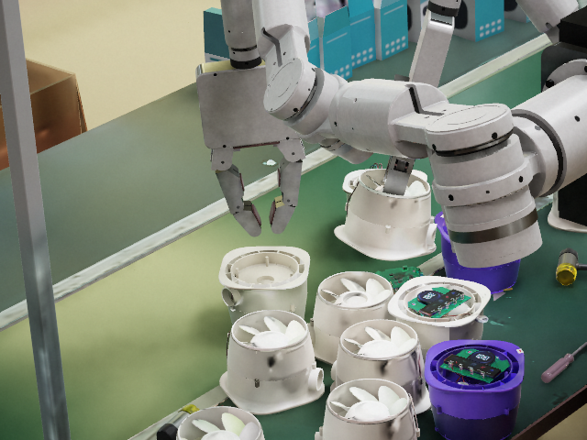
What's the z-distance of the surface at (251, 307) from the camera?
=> 10.0 feet or so.
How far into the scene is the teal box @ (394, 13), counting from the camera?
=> It's 13.3 feet away.
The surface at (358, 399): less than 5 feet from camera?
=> No
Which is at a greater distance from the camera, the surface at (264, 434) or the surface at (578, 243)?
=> My answer is the surface at (578, 243).
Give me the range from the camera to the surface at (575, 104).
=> The camera is 7.8 feet from the surface at (575, 104).
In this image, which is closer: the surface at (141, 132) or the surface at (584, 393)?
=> Pretty sure it's the surface at (584, 393).
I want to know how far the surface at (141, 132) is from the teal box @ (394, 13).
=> Straight line: 2.0 feet.
